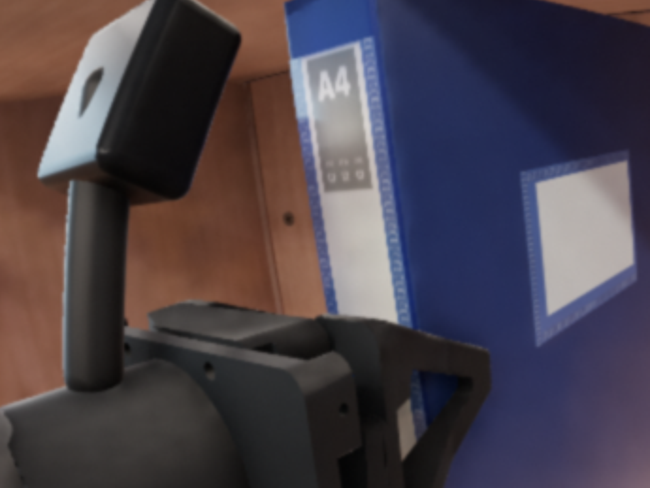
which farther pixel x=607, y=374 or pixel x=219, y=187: Pixel x=219, y=187.
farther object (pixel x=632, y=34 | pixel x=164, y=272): Pixel x=164, y=272.
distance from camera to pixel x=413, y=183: 187mm.
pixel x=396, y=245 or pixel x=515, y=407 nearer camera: Pixel x=396, y=245.
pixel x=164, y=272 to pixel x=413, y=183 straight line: 444mm.
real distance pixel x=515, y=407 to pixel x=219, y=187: 473mm.
